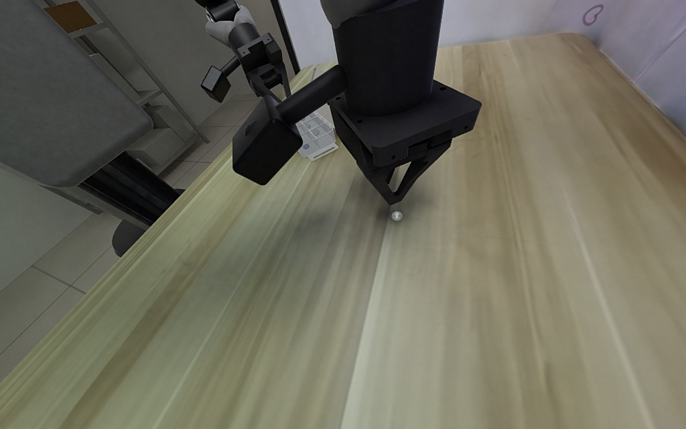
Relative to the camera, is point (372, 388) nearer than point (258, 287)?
yes
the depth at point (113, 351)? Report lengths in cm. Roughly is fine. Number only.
20
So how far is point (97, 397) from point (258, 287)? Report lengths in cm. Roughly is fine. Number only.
16
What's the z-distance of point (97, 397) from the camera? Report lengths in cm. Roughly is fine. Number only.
18
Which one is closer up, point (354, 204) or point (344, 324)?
point (344, 324)
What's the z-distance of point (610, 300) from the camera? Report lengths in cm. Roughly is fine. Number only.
15
